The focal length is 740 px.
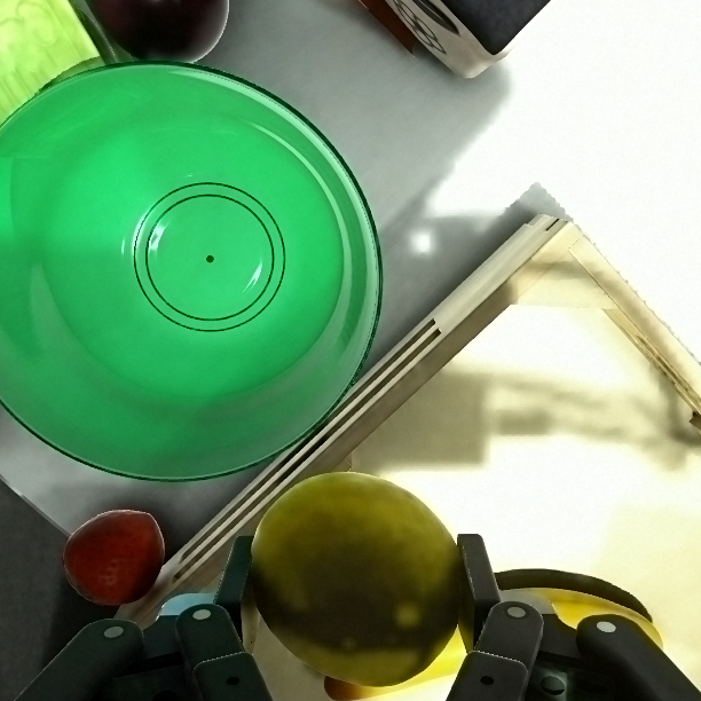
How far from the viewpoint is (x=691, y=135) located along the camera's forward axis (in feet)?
1.086

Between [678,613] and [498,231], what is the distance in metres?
0.224

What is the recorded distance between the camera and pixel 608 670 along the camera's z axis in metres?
0.146

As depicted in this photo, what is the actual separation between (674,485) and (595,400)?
6.2cm

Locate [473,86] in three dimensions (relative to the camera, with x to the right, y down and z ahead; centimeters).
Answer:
(5.4, -11.5, 32.6)

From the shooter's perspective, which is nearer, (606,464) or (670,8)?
(670,8)

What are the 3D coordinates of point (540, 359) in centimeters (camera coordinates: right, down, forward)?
(9.0, 0.4, 35.0)

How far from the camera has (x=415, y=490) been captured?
36.7 cm

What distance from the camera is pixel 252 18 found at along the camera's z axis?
320 mm

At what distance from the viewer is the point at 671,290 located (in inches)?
13.70

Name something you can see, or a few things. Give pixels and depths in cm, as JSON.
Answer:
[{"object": "small red fruit", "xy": [136, 552], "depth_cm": 34.3}, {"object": "green bowl", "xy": [226, 251], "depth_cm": 34.0}, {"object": "yellow rounded toy", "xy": [362, 617], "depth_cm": 17.3}]

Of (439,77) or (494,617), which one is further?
(439,77)

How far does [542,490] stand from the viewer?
14.45 inches

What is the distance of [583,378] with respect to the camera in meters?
0.353

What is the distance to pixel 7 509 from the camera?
3.850 ft

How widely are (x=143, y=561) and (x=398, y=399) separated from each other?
0.482ft

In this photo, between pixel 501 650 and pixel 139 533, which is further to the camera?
pixel 139 533

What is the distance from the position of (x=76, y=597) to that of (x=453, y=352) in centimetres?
111.5
